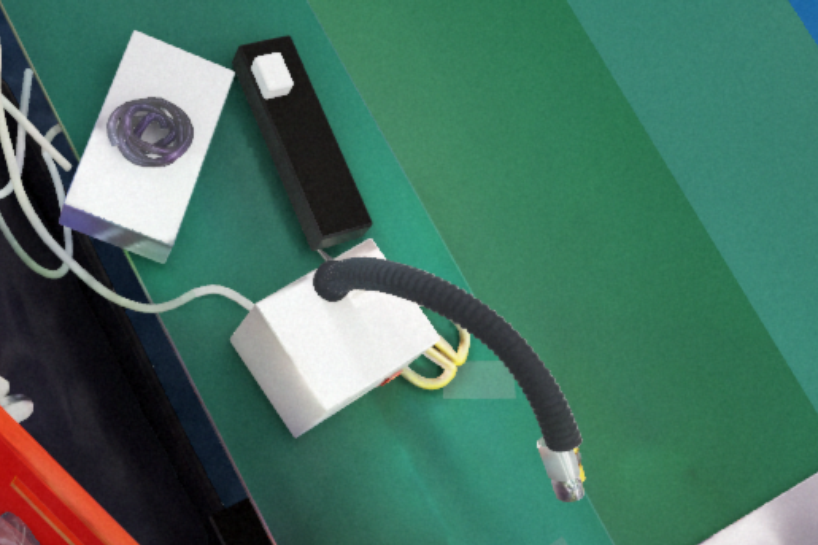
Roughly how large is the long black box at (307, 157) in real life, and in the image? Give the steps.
Physical span ≈ 25.6 cm
Edges: (258, 41), (344, 242)
Span in pixels = √((344 - 258)² + (242 - 41)²) = 219 px
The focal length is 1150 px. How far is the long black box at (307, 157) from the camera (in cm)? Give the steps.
Distance = focal length · physical span / span in pixels = 1150 · 25.6 / 219 = 134.4 cm
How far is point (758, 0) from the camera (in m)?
1.616
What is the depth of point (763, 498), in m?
1.354
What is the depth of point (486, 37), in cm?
146.2
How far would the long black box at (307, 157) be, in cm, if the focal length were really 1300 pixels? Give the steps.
Distance = focal length · physical span / span in pixels = 1300 · 25.6 / 219 = 152.0 cm
